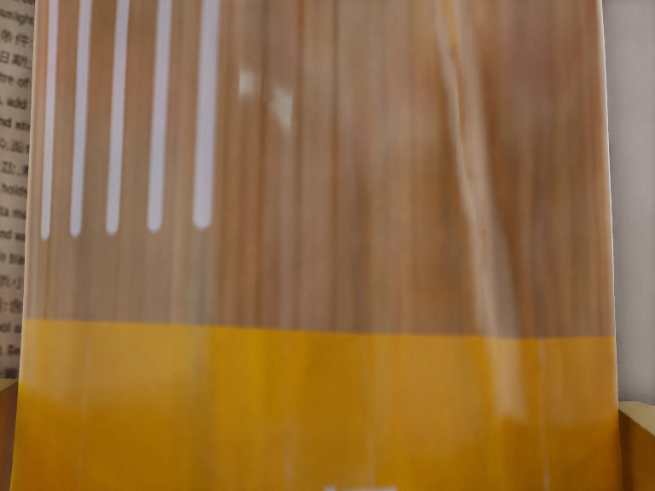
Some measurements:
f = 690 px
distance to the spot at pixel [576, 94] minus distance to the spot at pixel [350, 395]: 2 cm
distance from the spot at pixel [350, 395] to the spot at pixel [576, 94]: 5 cm
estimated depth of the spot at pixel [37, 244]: 8 cm
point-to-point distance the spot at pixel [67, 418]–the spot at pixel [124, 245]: 2 cm
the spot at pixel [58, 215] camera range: 8 cm
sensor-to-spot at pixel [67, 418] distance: 7 cm
